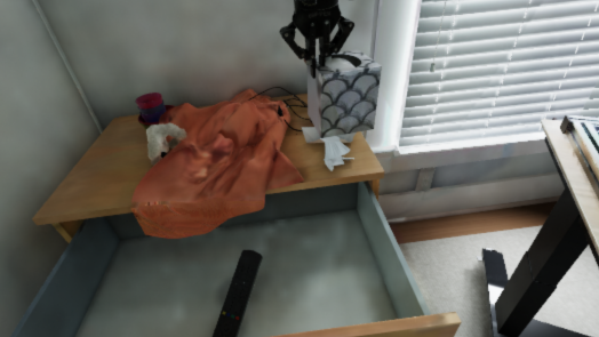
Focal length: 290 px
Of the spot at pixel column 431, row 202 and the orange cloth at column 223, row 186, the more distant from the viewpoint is the spot at pixel column 431, row 202.
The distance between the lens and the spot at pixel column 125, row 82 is 37.9 in.
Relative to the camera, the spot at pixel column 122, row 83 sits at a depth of 38.0 in.
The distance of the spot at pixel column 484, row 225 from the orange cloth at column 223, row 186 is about 55.1 in.
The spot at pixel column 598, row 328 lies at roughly 43.8 in from the camera.
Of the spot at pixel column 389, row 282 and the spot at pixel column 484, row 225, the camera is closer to the spot at pixel column 389, row 282.
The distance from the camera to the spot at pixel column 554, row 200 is 63.4 in.
